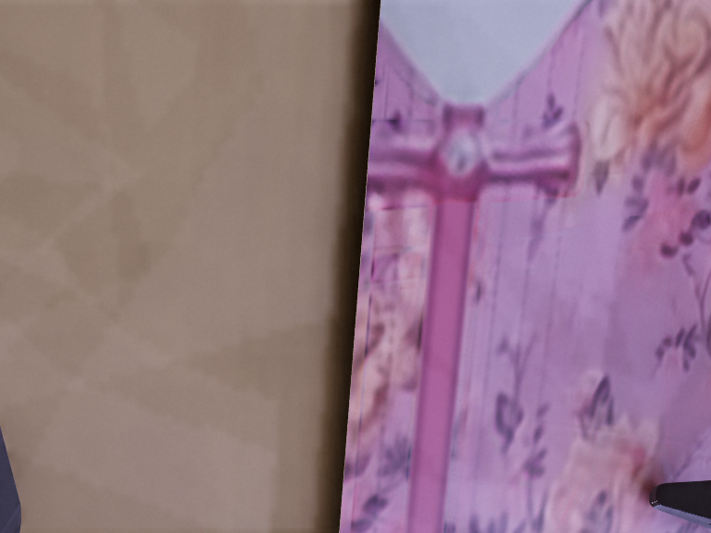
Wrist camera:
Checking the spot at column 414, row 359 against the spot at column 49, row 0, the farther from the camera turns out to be the spot at column 414, row 359.
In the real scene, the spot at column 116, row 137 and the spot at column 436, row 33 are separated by 6.3 cm, point to point.
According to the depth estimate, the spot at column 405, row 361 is 21.8 cm from the camera.
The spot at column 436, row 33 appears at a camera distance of 20.4 cm.
